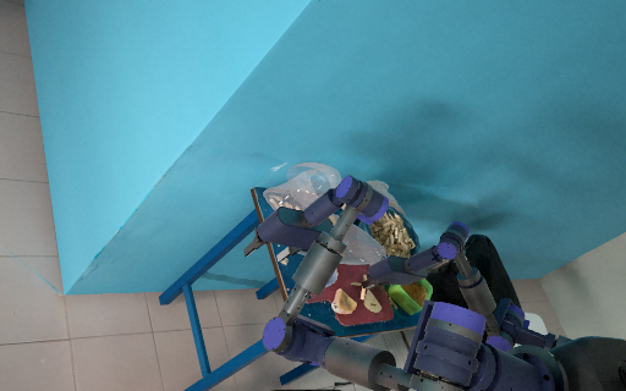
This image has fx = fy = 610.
point (488, 390) vs the green rectangular container at (408, 304), which is further away
Return JSON.
=> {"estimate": "green rectangular container at (408, 304)"}
Point (422, 343) is how far from the camera, in centimetres? Return JSON.
=> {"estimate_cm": 105}
How much distance separates the camera from point (358, 265), in centimetres? Return JSON.
=> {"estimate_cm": 192}
Tell me how far into the scene point (320, 341) sits, measured from the camera. I need it in centimetres. Return JSON.
=> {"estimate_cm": 128}
depth from camera for point (335, 313)
I need it in centimetres. Return JSON.
=> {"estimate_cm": 175}
How far into the scene is point (397, 282), counting from the camera, in centimetres? Return JSON.
=> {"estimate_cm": 175}
How far into the scene is point (372, 227), counting from the camera, in centimetres? Return JSON.
=> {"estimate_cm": 198}
What's the straight distance from the green rectangular container at (408, 304) over to point (488, 390), in centimetres? Return JSON.
=> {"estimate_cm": 85}
